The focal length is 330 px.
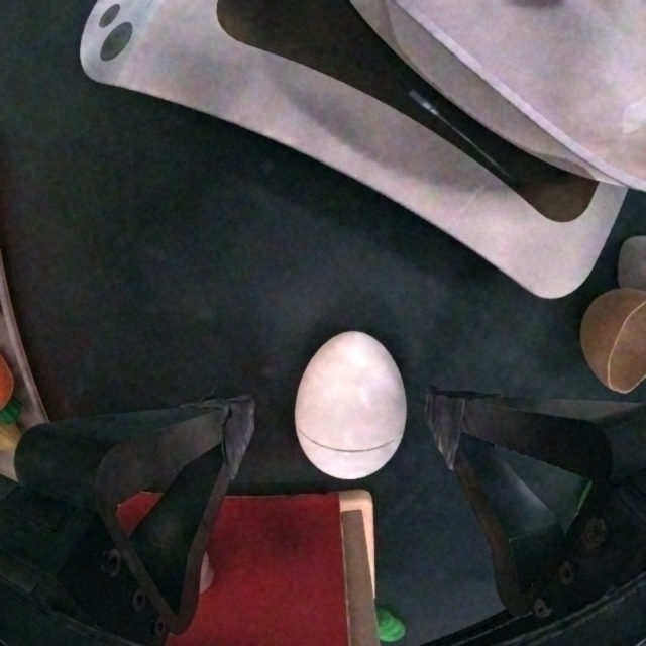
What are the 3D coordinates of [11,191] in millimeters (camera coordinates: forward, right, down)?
(93, -141, -60)

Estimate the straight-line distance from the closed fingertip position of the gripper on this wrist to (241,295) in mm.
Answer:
50

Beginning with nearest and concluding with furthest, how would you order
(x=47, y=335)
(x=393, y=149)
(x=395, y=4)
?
1. (x=395, y=4)
2. (x=393, y=149)
3. (x=47, y=335)

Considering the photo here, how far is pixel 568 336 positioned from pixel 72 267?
0.218m

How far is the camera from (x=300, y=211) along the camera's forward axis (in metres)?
0.103

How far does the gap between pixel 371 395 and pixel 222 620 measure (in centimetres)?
9.8

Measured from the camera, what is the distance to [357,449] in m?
0.091

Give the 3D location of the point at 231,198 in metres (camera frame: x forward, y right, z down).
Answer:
(0.101, -0.030, -0.041)

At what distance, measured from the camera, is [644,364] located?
0.311 feet

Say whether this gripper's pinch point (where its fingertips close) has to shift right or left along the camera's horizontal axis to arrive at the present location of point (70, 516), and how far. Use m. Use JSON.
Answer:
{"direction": "left", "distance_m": 0.042}

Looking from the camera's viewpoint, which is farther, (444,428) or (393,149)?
(444,428)

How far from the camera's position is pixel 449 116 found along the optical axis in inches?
2.48

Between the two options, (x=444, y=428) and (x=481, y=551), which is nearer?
(x=444, y=428)

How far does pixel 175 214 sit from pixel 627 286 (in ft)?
0.616

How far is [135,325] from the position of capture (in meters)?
0.117

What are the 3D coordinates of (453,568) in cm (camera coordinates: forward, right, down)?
(19.4, 10.2, 19.2)

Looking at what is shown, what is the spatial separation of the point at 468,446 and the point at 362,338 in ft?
0.149

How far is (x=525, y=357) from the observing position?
0.407ft

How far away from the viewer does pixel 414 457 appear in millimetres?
143

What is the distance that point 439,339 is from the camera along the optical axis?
120mm

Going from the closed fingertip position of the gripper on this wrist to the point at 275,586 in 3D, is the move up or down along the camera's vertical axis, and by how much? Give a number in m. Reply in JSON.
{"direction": "down", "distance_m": 0.070}

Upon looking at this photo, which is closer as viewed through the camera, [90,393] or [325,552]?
[325,552]

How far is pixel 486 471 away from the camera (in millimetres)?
76

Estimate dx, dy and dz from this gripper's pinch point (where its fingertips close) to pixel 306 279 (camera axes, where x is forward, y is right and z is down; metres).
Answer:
(0.000, -0.012, -0.041)

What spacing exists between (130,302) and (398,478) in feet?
0.476

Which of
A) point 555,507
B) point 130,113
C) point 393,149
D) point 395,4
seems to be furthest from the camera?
point 555,507

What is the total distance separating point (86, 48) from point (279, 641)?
19.7cm
